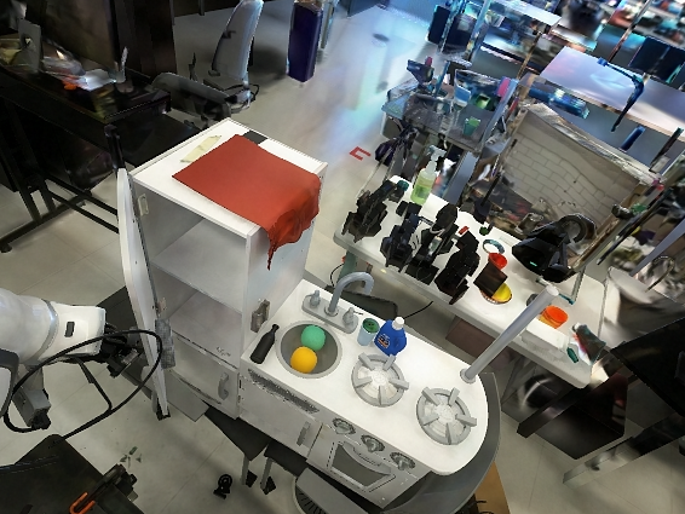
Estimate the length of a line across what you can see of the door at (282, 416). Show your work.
Physical size ≈ 23.6 cm
Edge pixels: (238, 391), (315, 436)
Size in pixels = √((315 − 238)² + (436 − 391)²) = 89 px
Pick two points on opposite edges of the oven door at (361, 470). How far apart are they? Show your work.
Physical size ≈ 24.9 cm
Edge pixels: (314, 443), (400, 493)
Size in pixels = √((400 − 314)² + (493 − 443)²) = 99 px
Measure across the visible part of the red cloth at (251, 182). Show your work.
Physical size ≈ 24.1 cm
Edge pixels: (215, 148), (302, 231)
Size in pixels = √((302 − 215)² + (231 − 148)²) = 120 px
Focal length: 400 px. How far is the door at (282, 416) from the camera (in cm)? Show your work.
Depth = focal length × physical size ÷ size in pixels = 400 × 23.6 ÷ 89 = 106.1 cm
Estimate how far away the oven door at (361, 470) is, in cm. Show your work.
Depth = focal length × physical size ÷ size in pixels = 400 × 24.9 ÷ 99 = 100.6 cm
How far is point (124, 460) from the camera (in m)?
1.501
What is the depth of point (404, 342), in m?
0.955
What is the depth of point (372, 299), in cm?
210.8
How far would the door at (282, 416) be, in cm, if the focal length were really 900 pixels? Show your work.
Depth = focal length × physical size ÷ size in pixels = 900 × 23.6 ÷ 89 = 238.7 cm
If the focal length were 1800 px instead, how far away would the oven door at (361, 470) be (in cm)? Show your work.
Depth = focal length × physical size ÷ size in pixels = 1800 × 24.9 ÷ 99 = 452.7 cm
